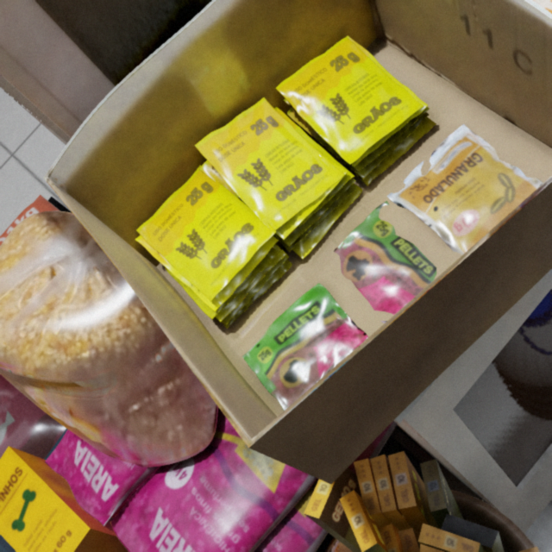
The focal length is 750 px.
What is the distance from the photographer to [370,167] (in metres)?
0.638

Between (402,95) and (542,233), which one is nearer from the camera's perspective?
(542,233)

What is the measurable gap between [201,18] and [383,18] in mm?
180

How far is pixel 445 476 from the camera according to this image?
1.194 metres

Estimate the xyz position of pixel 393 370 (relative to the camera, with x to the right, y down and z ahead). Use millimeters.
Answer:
(78, 63, 497)

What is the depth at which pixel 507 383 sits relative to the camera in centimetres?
75.8

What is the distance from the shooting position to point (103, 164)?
59.8cm

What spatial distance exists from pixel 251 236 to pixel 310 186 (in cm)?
6.5

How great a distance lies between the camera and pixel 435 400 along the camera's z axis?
2.102 ft

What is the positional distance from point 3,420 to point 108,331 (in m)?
0.571

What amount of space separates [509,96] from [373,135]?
11.1cm

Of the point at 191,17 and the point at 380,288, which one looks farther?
the point at 191,17

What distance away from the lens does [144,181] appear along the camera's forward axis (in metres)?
0.630

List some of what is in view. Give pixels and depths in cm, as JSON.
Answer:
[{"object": "boxed yellow packet", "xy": [291, 185], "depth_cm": 62.4}]

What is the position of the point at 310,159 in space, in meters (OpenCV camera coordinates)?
(0.029, -0.098, 0.631)

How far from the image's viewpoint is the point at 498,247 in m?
0.460

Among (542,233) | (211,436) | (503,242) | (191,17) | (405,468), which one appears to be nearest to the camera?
(503,242)

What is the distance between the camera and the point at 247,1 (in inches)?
23.36
